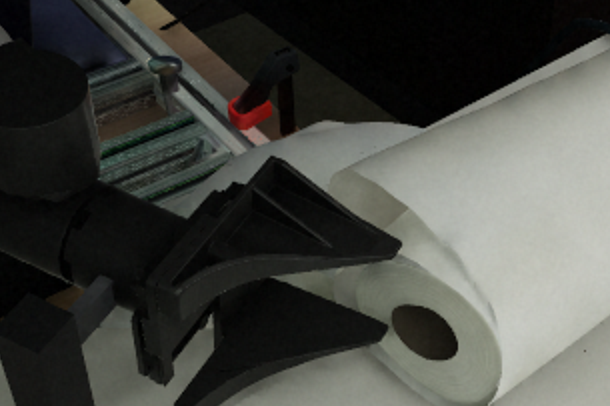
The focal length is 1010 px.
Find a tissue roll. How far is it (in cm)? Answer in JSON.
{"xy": [485, 273], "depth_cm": 53.5}
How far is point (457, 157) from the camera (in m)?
0.58
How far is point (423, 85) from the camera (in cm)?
210.7
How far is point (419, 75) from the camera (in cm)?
210.2
